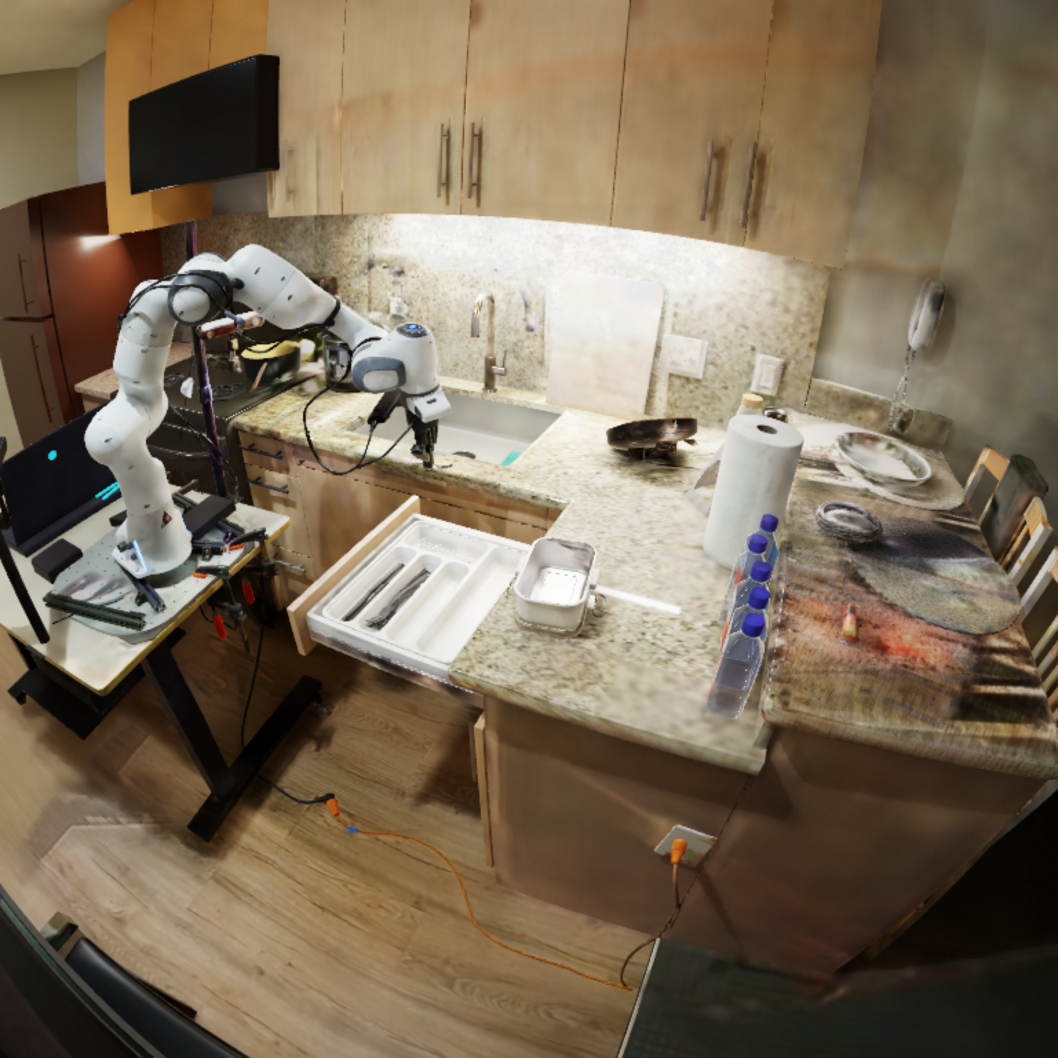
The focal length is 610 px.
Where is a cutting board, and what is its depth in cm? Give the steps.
Pixel: (582, 362)
Edges: (591, 411), (614, 276)
Apparent size = sqrt((614 - 591)^2 + (411 - 276)^2) = 137 px
Real size: about 41.6 cm
Distance = focal length * real size / apparent size = 610 * 41.6 / 137 = 185.2 cm
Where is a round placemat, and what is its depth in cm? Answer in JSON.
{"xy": [938, 499], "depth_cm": 129.4}
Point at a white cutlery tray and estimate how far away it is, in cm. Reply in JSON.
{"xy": [433, 633], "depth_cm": 110.4}
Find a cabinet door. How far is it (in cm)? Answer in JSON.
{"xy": [555, 73], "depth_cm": 113.8}
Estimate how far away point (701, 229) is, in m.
1.25
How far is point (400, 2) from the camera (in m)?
1.10
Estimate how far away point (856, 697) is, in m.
0.76
